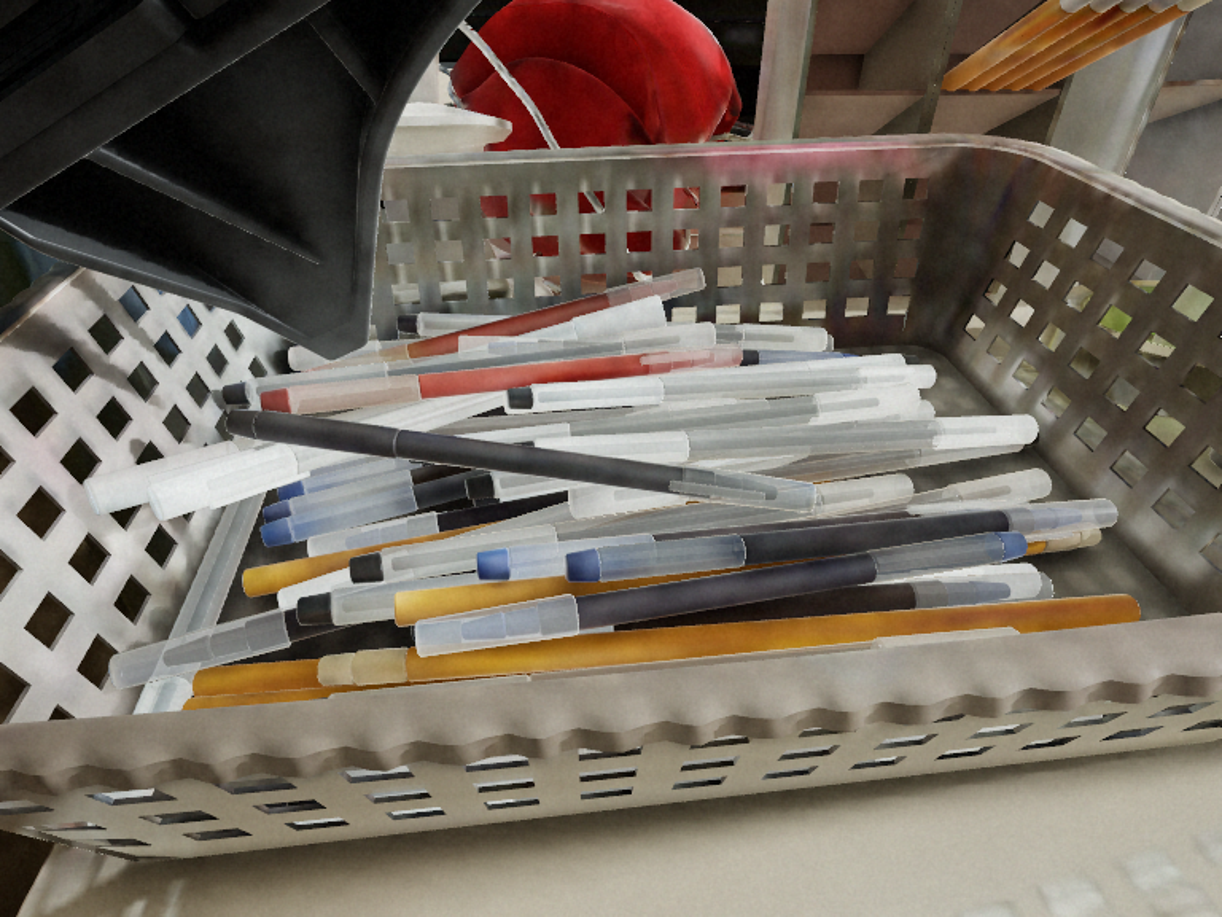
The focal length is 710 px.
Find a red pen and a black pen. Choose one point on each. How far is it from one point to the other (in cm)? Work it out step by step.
Red pen: at (451, 381), depth ~ 19.8 cm
Black pen: at (697, 483), depth ~ 17.0 cm
Gap in the image plane ~ 7.1 cm
Depth gap = 19.8 - 17.0 = 2.8 cm
Total distance = sqrt(gap in the image plane**2 + depth gap**2) = sqrt(7.1**2 + 2.8**2) = 7.6 cm
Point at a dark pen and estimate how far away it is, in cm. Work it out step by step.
Position in the image: (794, 577)
Opposite edges: (415, 641), (1024, 537)
Size in pixels = sqrt((1024 - 415)**2 + (641 - 537)**2) = 618 px
Real size ~ 14.0 cm
Depth = focal length * real size / size in pixels = 710 * 14.0 / 618 = 16.1 cm
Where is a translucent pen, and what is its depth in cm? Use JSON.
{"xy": [748, 441], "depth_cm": 18.9}
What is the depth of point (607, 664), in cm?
15.0
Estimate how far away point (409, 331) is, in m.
0.244
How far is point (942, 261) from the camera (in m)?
0.264
